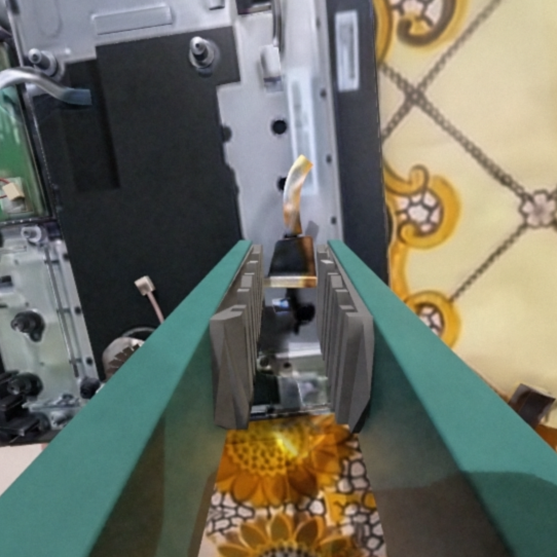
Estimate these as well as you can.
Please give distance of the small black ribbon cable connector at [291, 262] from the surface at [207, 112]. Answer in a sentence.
The direct distance between the small black ribbon cable connector at [291, 262] and the surface at [207, 112] works out to 6.4 centimetres.
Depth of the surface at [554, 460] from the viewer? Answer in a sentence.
Along the camera's viewing axis, the surface at [554, 460] is 1.7 centimetres out.
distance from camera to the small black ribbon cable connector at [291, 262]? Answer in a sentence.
From the look of it, the small black ribbon cable connector at [291, 262] is 7.7 centimetres from the camera.
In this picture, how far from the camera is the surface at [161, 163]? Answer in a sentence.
From the lens, the surface at [161, 163] is about 9.0 centimetres away.
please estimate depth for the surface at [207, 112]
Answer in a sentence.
The distance from the camera to the surface at [207, 112] is 8.6 centimetres.
